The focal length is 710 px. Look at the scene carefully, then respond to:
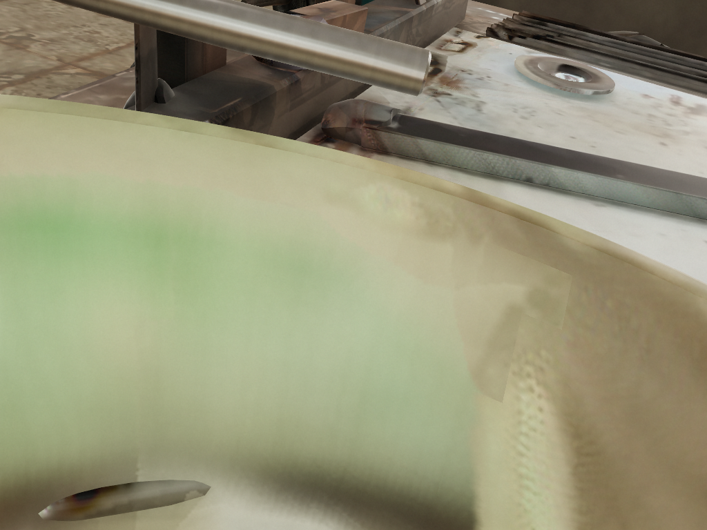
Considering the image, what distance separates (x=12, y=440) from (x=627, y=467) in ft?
0.58

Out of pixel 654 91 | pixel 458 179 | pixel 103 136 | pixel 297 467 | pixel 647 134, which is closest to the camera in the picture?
pixel 103 136

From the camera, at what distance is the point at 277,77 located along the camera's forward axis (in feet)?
1.57

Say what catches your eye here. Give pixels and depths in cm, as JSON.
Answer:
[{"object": "grinding disc", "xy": [594, 80], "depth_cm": 69.1}, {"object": "silver metal rod", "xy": [262, 24], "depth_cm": 22.6}]

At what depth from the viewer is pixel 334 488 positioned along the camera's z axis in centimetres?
23.2

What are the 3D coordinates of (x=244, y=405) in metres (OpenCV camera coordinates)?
(-0.035, 0.045, 0.227)

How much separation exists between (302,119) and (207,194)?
318 mm

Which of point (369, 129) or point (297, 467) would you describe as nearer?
point (297, 467)

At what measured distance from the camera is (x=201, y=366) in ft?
0.73

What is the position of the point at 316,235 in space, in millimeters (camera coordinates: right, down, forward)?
(-11, -9, 215)

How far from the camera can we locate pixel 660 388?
194 mm

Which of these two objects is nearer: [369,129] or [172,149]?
[172,149]

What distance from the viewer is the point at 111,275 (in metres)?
0.21

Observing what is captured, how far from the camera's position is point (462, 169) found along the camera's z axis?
1.614 ft

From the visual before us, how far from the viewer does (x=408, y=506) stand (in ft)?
0.75

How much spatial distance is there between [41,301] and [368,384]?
100mm

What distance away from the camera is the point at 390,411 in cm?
22.5

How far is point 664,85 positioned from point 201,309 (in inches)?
29.40
